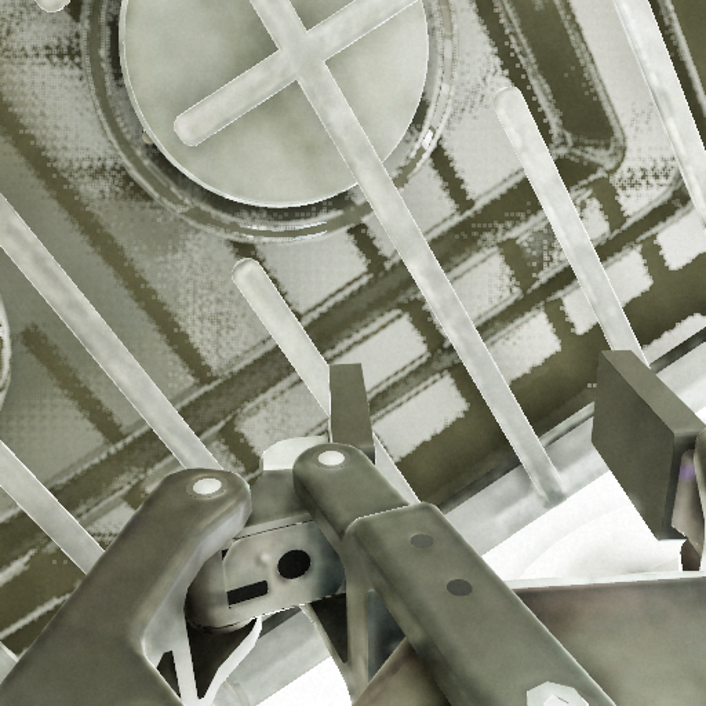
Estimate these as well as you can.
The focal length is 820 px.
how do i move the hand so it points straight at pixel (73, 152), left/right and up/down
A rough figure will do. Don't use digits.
Twelve centimetres to the left, three centimetres up
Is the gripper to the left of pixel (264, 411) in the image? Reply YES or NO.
NO
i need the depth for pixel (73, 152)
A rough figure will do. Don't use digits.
Thirty centimetres
